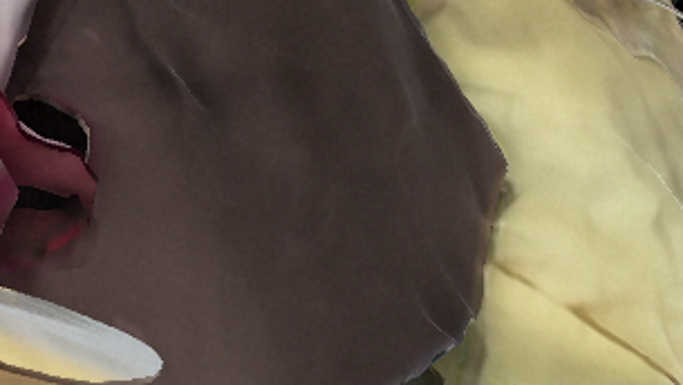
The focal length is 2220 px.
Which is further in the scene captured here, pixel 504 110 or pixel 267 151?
pixel 504 110

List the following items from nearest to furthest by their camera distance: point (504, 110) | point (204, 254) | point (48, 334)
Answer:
point (48, 334)
point (204, 254)
point (504, 110)

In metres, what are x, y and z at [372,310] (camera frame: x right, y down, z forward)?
(0.009, 0.033, 0.630)

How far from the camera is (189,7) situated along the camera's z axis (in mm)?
636

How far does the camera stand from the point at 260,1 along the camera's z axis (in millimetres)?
644

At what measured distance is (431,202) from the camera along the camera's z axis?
0.670 metres

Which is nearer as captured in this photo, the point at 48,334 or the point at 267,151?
the point at 48,334

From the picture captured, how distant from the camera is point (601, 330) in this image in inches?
27.72

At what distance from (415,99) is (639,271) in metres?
0.101

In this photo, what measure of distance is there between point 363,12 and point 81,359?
0.755 ft

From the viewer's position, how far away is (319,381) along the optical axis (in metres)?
0.614

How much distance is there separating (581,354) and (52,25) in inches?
7.99

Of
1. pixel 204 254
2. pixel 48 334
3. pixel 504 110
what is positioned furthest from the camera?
pixel 504 110

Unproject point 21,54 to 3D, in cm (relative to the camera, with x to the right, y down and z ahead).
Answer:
(-8.6, -3.7, 59.2)

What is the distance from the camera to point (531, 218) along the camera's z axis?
2.348ft

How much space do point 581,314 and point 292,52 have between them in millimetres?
132

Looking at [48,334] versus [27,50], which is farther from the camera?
[27,50]

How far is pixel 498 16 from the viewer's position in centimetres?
75.6

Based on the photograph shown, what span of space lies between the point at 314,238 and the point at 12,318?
168mm

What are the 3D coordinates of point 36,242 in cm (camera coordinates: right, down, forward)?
(-7.9, 1.3, 57.3)

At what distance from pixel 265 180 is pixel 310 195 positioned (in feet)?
0.052

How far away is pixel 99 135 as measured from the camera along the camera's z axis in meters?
0.586

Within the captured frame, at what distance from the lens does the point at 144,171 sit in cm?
58.9
